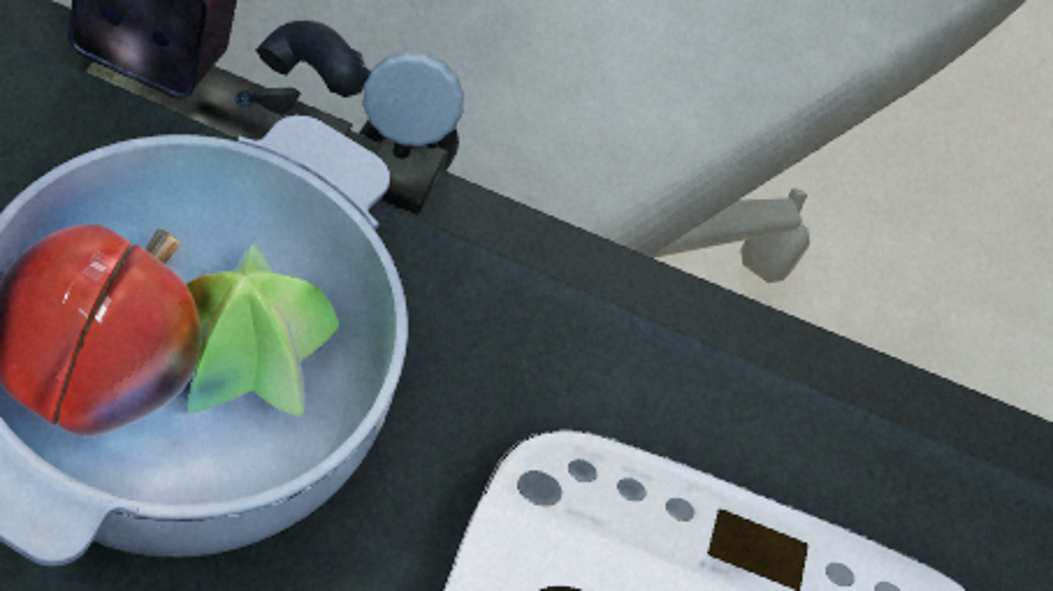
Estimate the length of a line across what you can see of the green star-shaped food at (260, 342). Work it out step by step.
Real size ~ 4.3 cm
Opposite edges: (258, 395), (264, 252)
Size in pixels = sqrt((264 - 258)**2 + (395 - 252)**2) = 143 px
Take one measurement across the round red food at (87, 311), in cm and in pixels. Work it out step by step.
Real size ~ 5.6 cm
Opposite edges: (65, 227), (118, 429)
Size in pixels = sqrt((118 - 65)**2 + (429 - 227)**2) = 209 px
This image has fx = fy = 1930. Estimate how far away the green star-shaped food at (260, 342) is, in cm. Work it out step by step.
Depth = focal length * real size / size in pixels = 1930 * 4.3 / 143 = 58.0 cm
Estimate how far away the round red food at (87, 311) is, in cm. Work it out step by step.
Depth = focal length * real size / size in pixels = 1930 * 5.6 / 209 = 51.7 cm
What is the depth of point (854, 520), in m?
0.583
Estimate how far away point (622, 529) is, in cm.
53.2
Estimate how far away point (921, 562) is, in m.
0.579
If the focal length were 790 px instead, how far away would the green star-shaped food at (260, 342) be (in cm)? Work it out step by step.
Depth = focal length * real size / size in pixels = 790 * 4.3 / 143 = 23.8 cm
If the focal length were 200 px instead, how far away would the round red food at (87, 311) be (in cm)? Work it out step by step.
Depth = focal length * real size / size in pixels = 200 * 5.6 / 209 = 5.4 cm
